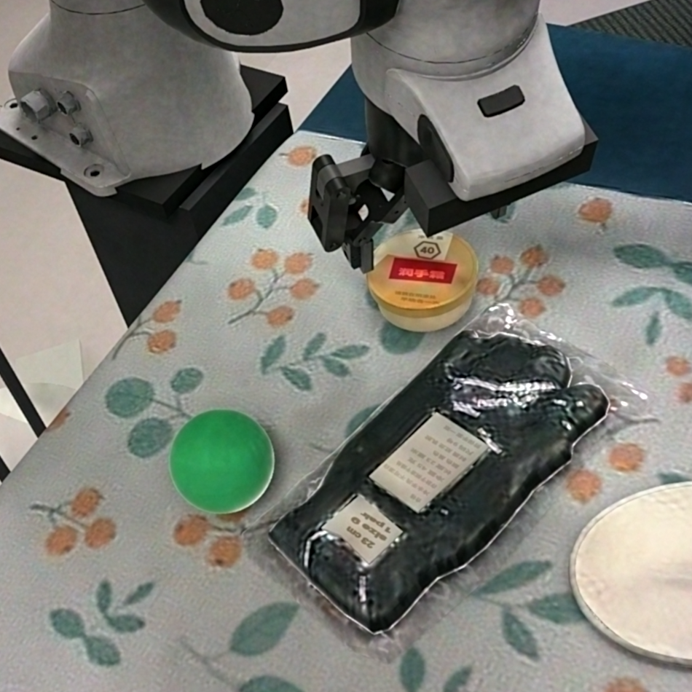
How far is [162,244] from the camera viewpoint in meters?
0.908

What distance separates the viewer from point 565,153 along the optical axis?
49.7cm

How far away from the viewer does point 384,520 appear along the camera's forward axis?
0.618 m

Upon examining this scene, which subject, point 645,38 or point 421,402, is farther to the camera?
point 645,38

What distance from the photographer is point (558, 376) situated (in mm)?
676

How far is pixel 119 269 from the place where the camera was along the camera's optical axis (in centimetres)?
98.4

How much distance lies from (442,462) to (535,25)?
0.256m

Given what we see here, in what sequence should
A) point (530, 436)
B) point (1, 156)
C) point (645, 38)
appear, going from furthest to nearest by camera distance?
point (645, 38)
point (1, 156)
point (530, 436)

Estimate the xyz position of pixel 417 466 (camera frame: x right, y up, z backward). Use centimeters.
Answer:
(4.2, -7.0, -63.8)

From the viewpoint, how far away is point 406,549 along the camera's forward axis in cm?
60.7

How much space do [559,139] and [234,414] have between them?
255 millimetres

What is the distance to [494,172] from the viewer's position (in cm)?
48.7

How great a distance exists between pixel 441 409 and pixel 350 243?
0.378ft

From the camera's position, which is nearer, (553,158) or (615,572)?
(553,158)

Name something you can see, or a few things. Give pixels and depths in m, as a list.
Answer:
- black gloves (543, 419): 0.652 m
- green ball (234, 455): 0.621 m

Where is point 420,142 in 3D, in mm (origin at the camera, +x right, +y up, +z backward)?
(35, 95, -511)

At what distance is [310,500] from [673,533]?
0.673 feet

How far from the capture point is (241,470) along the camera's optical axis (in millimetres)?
622
